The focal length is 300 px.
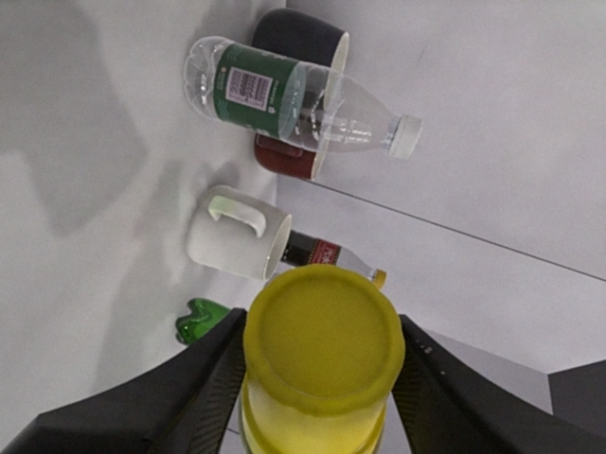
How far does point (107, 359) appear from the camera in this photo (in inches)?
10.13

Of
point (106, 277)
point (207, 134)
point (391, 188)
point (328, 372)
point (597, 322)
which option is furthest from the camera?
point (597, 322)

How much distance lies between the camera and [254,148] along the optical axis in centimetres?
40.7

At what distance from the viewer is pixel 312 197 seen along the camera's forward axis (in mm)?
600

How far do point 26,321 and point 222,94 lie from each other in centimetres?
18.5

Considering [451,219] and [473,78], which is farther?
[451,219]

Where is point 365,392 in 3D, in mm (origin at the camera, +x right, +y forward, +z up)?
(17, 81, -44)

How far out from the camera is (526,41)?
0.309 m

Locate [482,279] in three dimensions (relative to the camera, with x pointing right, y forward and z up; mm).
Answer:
(363, 614, -106)

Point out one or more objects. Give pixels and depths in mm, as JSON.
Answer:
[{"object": "clear water bottle", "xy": [309, 97], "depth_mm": 206}, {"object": "white mug", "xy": [222, 243], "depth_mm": 305}]

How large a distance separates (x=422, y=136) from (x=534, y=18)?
0.532 feet

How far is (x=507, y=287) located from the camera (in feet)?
1.987

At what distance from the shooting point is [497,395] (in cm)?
6.5

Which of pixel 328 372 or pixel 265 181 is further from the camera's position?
pixel 265 181

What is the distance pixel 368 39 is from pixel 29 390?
44.1cm

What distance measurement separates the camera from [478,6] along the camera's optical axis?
0.301m

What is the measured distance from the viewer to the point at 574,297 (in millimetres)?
564

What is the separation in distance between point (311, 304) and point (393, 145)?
156mm
